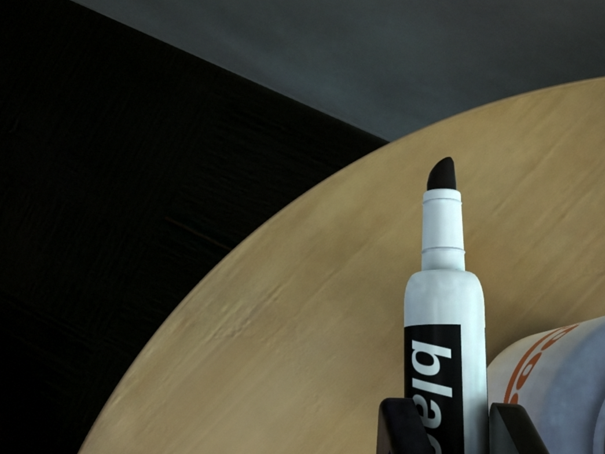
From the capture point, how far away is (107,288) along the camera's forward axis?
45.28 inches

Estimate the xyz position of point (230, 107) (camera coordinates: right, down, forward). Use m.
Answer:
(-0.105, -0.175, 1.179)

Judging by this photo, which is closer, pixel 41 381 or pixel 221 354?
pixel 221 354

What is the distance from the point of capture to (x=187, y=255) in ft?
3.761

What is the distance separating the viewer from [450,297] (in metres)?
0.164

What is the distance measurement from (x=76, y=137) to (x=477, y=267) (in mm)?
882

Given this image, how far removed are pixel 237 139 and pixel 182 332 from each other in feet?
2.425

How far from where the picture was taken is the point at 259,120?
1.171 metres

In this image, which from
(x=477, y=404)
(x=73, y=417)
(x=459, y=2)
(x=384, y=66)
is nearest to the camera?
(x=477, y=404)

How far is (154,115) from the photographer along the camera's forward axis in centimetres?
119.0

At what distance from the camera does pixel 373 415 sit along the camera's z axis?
436 millimetres

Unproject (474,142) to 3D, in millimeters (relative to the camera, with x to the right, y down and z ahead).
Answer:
(97, -47, 457)

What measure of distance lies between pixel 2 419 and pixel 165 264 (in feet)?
1.040

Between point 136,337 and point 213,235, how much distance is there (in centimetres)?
18.0

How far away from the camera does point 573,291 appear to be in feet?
1.433

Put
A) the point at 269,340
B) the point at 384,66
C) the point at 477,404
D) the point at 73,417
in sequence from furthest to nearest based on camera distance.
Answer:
the point at 73,417 → the point at 384,66 → the point at 269,340 → the point at 477,404

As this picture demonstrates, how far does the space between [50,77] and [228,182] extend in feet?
1.075

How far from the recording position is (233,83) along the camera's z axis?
1186 millimetres

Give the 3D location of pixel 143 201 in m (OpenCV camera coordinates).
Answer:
(-0.230, -0.037, 1.168)

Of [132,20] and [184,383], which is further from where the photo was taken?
[132,20]

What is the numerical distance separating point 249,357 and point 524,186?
0.180 metres

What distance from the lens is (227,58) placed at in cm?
112.6

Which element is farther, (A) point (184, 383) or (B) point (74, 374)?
(B) point (74, 374)
